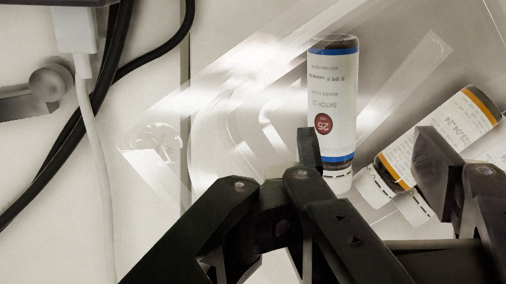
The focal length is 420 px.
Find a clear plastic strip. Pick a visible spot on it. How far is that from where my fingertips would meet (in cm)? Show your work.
Where the fingertips would meet: at (359, 146), depth ≈ 17.3 cm
Clear plastic strip: at (379, 108), depth ≈ 22.0 cm
Forward = object depth − fingertip depth = 22.0 − 17.3 = 4.7 cm
Right of the fingertips ≈ 1.9 cm
Down from the fingertips ≈ -1.7 cm
Distance = √(forward² + right² + down²) = √(4.7² + 1.9² + (-1.7)²) = 5.3 cm
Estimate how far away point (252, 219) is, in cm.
11.8
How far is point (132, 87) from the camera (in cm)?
21.6
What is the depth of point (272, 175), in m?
0.14
